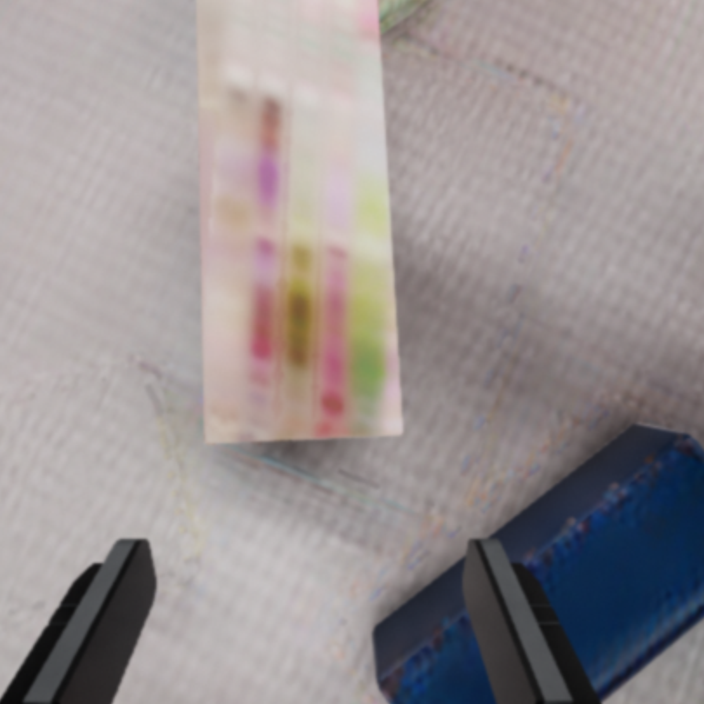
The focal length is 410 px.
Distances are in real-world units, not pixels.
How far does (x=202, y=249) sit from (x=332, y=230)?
0.034 m

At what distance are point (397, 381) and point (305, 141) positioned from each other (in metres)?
0.067

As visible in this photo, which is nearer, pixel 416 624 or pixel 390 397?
pixel 390 397

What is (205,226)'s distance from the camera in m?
0.101

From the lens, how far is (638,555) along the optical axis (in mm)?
176

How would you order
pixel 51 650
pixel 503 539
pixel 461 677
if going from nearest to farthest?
pixel 51 650
pixel 461 677
pixel 503 539

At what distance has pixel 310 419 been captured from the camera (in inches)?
4.10

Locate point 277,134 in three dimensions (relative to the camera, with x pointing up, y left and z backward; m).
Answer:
(0.059, 0.021, -0.103)

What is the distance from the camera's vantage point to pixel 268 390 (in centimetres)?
10.3

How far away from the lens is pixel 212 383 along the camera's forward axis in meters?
0.102

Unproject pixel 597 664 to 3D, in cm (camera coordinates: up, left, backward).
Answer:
(-11.7, -9.2, -17.5)

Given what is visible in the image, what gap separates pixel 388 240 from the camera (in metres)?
0.106

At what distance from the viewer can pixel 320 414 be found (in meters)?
0.104

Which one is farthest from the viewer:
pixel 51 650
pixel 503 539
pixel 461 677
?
pixel 503 539

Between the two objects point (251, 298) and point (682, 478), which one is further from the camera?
point (682, 478)

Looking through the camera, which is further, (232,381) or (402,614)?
(402,614)

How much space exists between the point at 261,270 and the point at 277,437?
42 millimetres

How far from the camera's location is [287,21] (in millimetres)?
103

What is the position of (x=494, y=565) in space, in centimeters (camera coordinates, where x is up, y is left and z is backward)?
(-5.0, -3.3, -10.6)

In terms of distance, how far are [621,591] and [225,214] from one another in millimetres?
200

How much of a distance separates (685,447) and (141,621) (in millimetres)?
202

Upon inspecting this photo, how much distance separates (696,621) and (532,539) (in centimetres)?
6.4

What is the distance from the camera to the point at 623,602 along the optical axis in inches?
6.91
